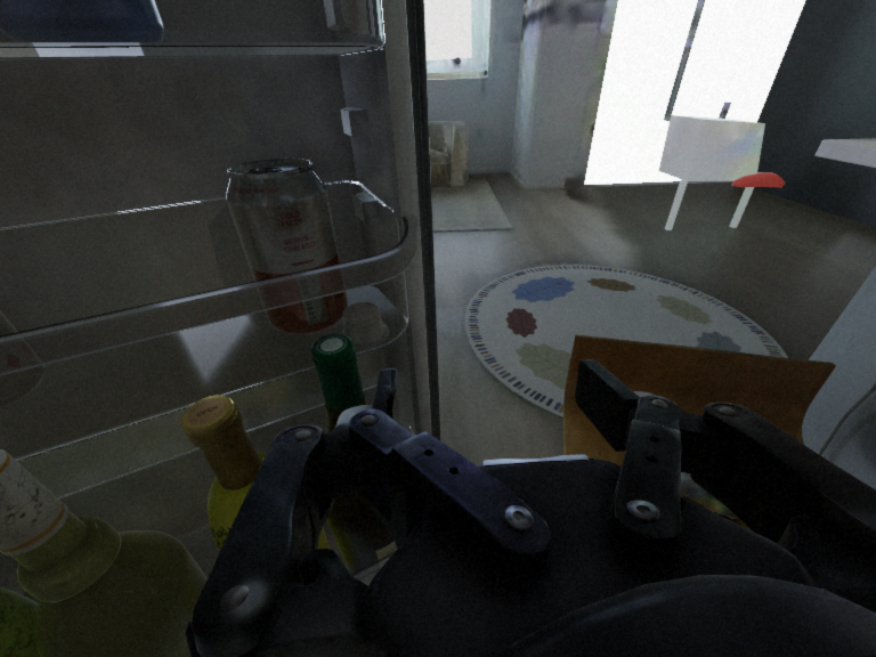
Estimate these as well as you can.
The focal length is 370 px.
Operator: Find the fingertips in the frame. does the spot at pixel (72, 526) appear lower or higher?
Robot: Lower
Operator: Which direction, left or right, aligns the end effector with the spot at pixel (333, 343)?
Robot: Left
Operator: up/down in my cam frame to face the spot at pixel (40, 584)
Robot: Down
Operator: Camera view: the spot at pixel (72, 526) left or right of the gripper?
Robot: Left
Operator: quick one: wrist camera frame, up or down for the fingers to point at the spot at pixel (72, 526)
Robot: Down
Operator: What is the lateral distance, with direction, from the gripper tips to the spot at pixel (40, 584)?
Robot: Left: 24.4 cm
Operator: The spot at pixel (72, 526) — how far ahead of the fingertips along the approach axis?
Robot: 2.8 cm
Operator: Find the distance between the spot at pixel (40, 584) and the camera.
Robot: 20.6 cm
